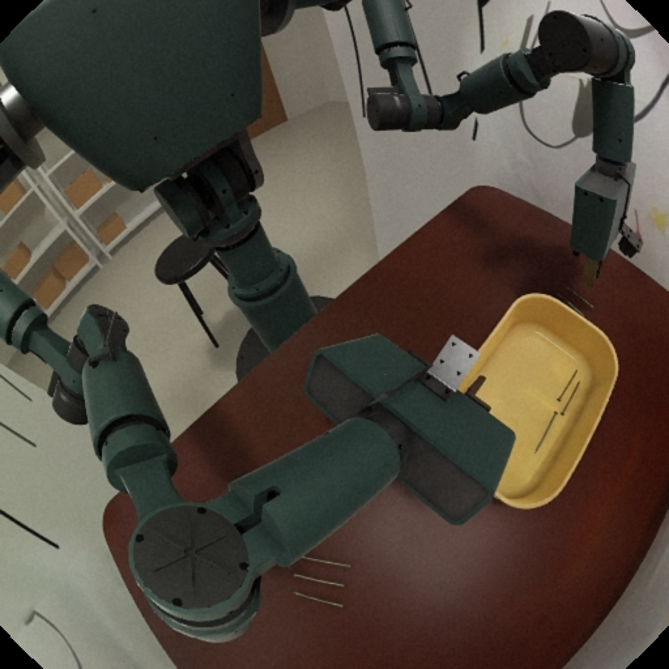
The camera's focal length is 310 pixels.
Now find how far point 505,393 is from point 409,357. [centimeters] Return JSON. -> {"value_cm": 18.1}
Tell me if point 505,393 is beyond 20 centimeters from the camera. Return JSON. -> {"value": true}
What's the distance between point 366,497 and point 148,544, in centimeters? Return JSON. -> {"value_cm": 10.2}
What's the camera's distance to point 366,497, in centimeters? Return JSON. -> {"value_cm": 13.5}
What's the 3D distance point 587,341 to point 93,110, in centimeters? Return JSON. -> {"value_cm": 64.0}
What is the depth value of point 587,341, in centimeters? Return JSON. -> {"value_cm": 30.1}
